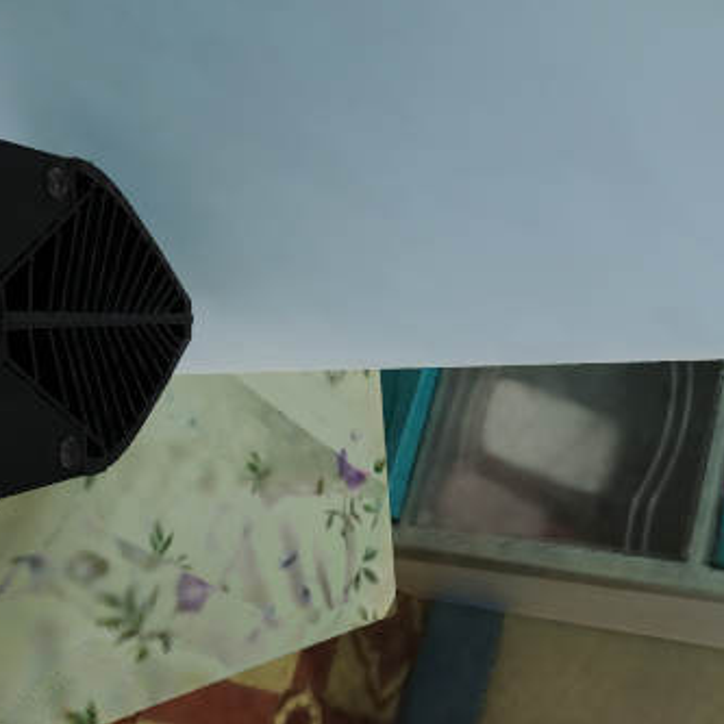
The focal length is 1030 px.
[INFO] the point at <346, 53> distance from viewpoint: 13.2 cm.
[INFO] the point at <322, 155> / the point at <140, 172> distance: 4.0 cm.
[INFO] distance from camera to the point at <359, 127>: 14.5 cm.
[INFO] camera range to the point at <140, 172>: 18.0 cm.
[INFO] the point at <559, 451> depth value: 105.1 cm.
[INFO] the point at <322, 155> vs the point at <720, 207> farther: The point at <322, 155>.
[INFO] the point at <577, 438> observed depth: 104.2 cm.
